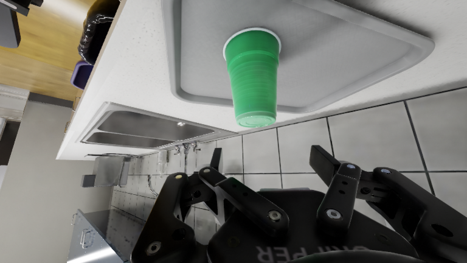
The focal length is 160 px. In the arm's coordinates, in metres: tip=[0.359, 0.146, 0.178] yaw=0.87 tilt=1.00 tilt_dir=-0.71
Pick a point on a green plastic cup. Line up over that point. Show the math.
Green plastic cup: at (260, 56)
Going straight down, the gripper lands at: (255, 23)
Offset right in the picture ~ 0.007 m
Offset up in the picture ~ -0.014 m
Picture right, in the arm's axes = (cos(yaw), sin(yaw)) = (cos(0.87), sin(0.87)) = (0.645, 0.764)
Picture up, in the arm's axes = (-sin(yaw), cos(yaw)) = (-0.764, 0.645)
Move = offset right * picture right + offset up * picture up = 0.007 * (0.645, 0.764) + (-0.014) * (-0.764, 0.645) = (0.015, -0.004) m
Target = tip + move = (0.359, 0.146) + (0.015, -0.004) = (0.374, 0.142) m
Distance to move = sqrt(0.015**2 + (-0.004)**2) = 0.016 m
Already lined up (within 0.02 m)? 0.016 < 0.02, so yes
